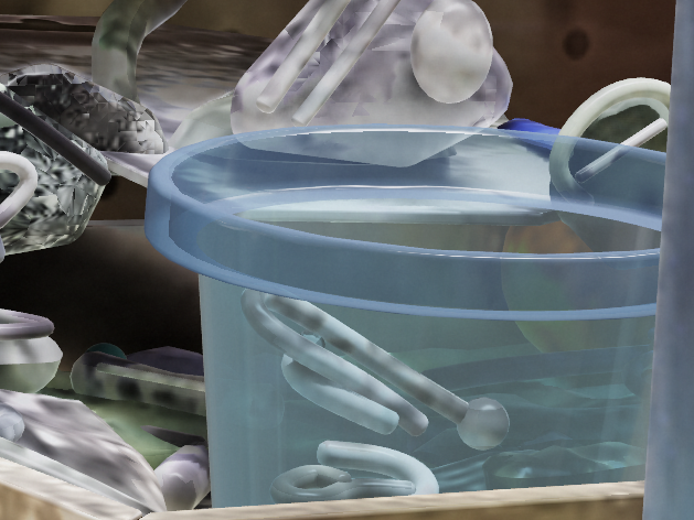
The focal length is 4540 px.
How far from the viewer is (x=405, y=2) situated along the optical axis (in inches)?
26.33

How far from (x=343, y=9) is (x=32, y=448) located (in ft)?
0.287

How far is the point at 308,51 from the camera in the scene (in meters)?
0.651

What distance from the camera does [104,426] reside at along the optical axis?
632 millimetres

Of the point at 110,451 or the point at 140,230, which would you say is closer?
the point at 110,451

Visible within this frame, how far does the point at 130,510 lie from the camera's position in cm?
50.5

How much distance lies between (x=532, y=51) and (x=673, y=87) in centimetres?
59.7

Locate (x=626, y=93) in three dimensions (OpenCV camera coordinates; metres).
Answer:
(0.041, -0.025, 0.668)

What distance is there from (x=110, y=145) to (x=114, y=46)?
4.8cm

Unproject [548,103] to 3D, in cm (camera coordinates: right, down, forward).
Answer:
(3.9, -3.1, 88.7)

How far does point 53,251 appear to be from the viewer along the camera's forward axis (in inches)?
29.36

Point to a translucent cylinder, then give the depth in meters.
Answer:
(162, 387), 0.690 meters

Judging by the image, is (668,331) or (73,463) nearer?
(668,331)

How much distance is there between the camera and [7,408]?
1.989 ft

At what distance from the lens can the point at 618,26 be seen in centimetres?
89.2

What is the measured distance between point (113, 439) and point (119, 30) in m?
0.118

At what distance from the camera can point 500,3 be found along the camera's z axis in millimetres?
879

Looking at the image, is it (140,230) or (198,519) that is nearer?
(198,519)
